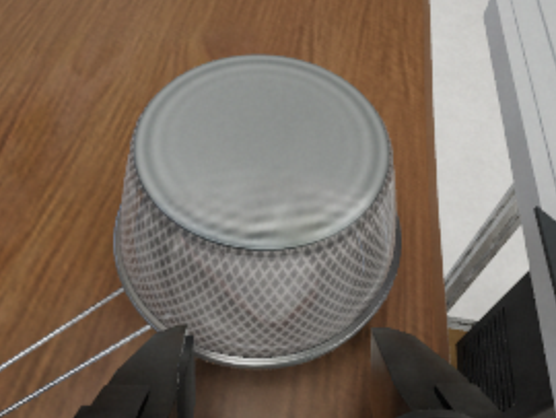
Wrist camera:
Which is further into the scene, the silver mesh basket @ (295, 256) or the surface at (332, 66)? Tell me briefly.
The farther one is the surface at (332, 66).
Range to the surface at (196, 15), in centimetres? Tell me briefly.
It's about 32.7 cm away.
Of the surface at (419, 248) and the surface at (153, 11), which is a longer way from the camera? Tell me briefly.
Farther: the surface at (153, 11)
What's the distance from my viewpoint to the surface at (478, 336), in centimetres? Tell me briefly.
Somewhere near 61.9 cm.
